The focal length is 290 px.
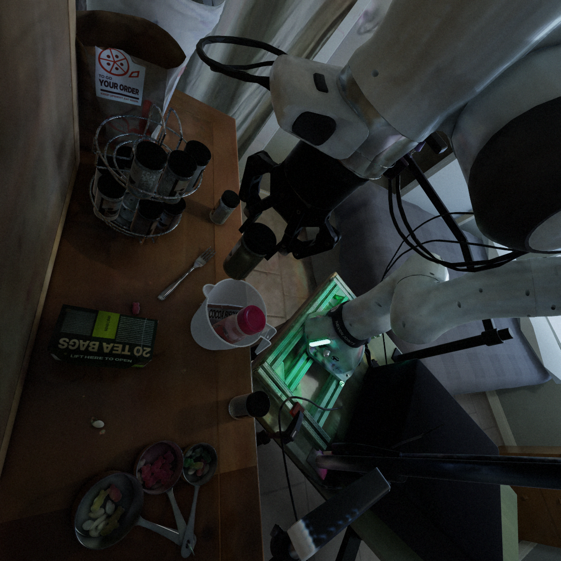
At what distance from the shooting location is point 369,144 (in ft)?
0.74

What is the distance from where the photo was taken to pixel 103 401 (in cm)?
47.7

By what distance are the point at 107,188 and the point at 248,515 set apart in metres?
0.64

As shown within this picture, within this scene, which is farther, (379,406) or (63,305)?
(379,406)

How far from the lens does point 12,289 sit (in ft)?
1.04

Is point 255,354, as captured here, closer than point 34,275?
No

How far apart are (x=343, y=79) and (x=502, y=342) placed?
0.95 m

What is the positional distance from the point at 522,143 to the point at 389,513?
900mm

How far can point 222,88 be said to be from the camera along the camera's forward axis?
1.35 metres

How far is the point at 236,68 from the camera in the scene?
1.169ft

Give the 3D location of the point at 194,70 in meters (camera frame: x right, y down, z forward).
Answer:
(-0.353, -0.864, 1.199)

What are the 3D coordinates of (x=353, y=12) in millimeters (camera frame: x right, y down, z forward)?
(313, -1144, 1240)

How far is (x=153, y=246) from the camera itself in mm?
634

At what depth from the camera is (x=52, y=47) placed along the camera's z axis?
329 millimetres

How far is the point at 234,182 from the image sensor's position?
0.86m

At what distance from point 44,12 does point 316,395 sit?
2.918ft

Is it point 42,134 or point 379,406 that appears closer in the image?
point 42,134
